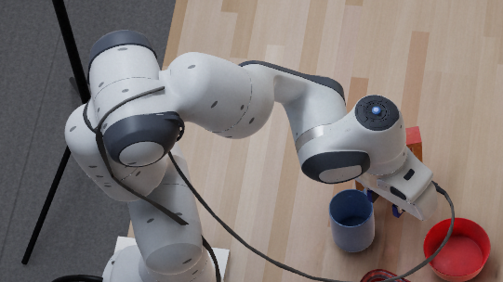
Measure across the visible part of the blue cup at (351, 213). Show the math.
True size ≈ 11.6 cm
Opposite edges: (350, 189), (353, 252)
Apparent size = √((353 - 350)² + (252 - 189)²) = 63 px
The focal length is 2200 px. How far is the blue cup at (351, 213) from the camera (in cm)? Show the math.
Distance from the camera = focal length · true size / apparent size = 2200 · 11.6 / 63 = 405.1 cm
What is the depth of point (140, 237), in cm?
354.7
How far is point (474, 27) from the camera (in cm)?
415.6
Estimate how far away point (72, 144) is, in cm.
336.1
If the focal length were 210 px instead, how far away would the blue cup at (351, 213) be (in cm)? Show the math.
Distance from the camera = focal length · true size / apparent size = 210 · 11.6 / 63 = 38.7 cm
